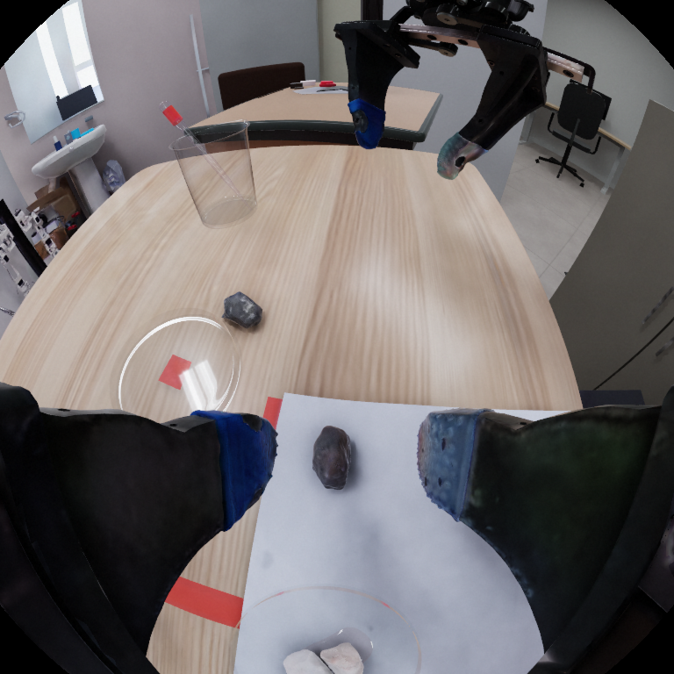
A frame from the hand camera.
From the viewpoint of this photo, the dark grey mineral at <236, 311> is 0.19 m away.
The estimated depth of the surface at <452, 225> from the camera is 0.27 m.
Measured from the camera, the surface at <197, 215> is 0.29 m away.
Between the surface at <482, 107> and the clear beaker at <206, 175>, the lens is nearest to the surface at <482, 107>.
The clear tube at <176, 121> is at a depth of 0.20 m.
Between the dark grey mineral at <236, 311> and the clear tube at <176, 121>, the distance is 0.20 m.
